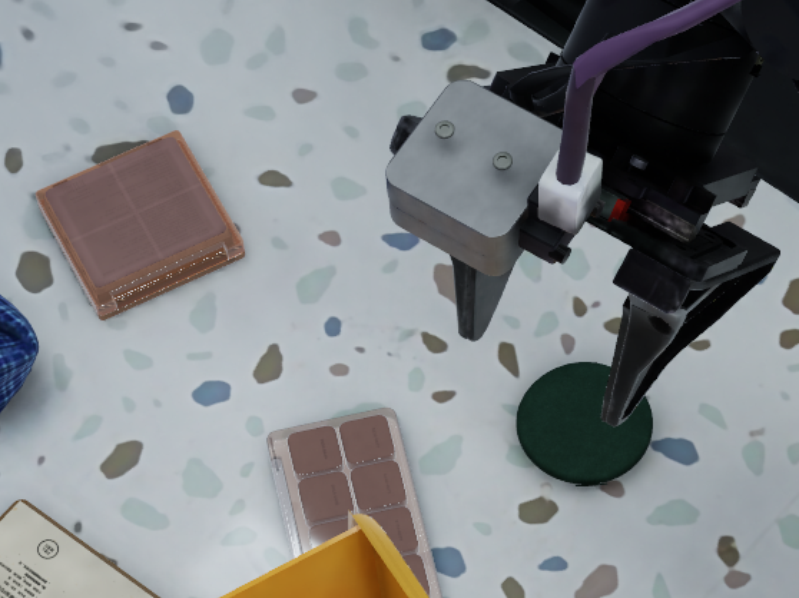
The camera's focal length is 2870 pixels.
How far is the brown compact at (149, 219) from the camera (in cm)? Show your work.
True size: about 6.8 cm
Edges: (65, 257), (214, 191)
Apparent size = sqrt((214 - 65)^2 + (257 - 191)^2) = 163 px
Depth = focal length * true size / apparent size = 2870 * 6.8 / 163 = 119.7 cm
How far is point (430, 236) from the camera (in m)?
0.83
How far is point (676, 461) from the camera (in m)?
1.13
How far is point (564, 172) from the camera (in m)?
0.79
